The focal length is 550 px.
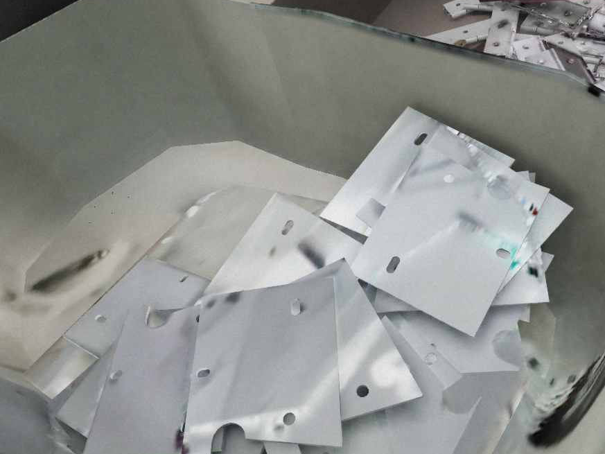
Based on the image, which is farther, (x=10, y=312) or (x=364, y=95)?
(x=10, y=312)

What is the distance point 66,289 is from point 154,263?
0.329 feet

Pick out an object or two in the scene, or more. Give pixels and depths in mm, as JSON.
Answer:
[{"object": "loose silver plate", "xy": [398, 158], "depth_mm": 248}]

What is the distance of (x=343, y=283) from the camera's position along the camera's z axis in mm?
225

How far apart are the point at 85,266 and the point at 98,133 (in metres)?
0.097

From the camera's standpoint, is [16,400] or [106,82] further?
[106,82]

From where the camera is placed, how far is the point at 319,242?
246 millimetres

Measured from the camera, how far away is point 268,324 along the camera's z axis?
0.719 ft

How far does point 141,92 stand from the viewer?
393 millimetres

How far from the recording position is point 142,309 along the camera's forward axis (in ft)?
0.822

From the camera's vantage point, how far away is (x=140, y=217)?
37.6 cm

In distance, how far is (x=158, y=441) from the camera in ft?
0.669

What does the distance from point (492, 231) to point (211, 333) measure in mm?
121

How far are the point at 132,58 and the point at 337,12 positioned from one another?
14.8cm

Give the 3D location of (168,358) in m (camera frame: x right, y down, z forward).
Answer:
(-0.055, 0.054, 0.227)

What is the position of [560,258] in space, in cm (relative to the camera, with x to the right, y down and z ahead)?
(12.0, 1.5, 25.0)

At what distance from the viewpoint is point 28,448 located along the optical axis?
0.199m

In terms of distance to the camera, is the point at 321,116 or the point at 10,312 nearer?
the point at 321,116
